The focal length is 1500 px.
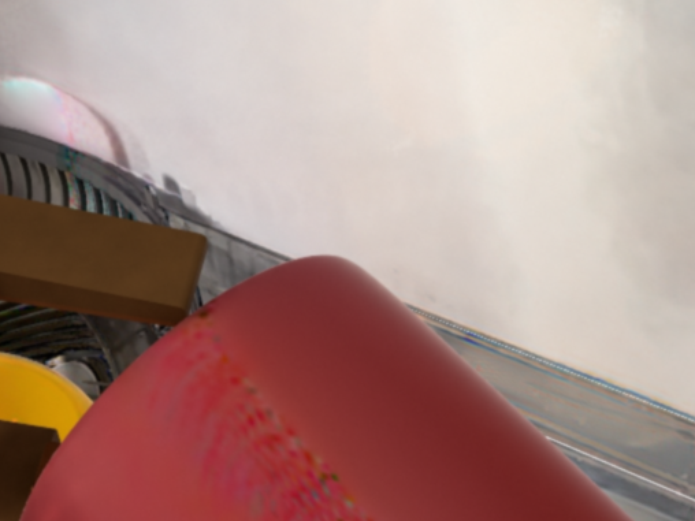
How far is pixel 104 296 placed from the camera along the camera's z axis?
214mm

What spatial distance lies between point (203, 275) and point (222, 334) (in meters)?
0.645

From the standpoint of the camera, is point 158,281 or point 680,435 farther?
point 680,435

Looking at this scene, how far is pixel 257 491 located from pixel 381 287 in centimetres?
4.7

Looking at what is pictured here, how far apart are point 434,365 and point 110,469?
4.9 cm

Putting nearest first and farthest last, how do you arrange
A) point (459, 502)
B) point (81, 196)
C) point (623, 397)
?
point (459, 502)
point (623, 397)
point (81, 196)

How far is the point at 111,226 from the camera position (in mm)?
220

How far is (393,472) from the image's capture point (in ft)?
0.661

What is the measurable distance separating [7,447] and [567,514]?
0.124m

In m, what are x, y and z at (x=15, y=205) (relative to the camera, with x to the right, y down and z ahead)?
(-0.049, -0.008, 0.220)

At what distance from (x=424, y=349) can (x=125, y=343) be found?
605mm

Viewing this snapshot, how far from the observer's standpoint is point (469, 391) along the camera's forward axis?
22.0cm

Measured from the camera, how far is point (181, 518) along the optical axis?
20.2cm

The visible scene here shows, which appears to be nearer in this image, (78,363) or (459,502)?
(459,502)

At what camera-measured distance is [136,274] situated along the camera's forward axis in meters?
0.215

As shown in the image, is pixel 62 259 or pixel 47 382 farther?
pixel 47 382

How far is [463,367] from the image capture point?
0.227 meters

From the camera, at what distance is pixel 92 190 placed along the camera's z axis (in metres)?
0.853

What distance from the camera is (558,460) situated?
219 mm

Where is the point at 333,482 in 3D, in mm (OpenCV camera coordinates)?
(-2, 30, 200)

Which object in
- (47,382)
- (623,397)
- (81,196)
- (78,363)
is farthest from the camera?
(81,196)

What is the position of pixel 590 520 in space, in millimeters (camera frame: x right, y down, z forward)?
(34, 36, 207)

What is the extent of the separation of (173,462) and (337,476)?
23 millimetres
